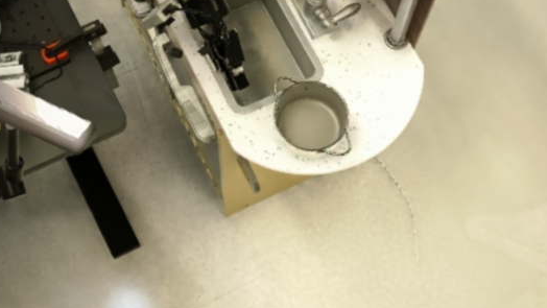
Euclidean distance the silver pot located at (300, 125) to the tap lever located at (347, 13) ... 22cm
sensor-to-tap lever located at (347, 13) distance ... 161cm
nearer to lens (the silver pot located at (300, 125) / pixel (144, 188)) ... the silver pot located at (300, 125)
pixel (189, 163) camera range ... 216cm
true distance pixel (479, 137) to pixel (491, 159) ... 6cm
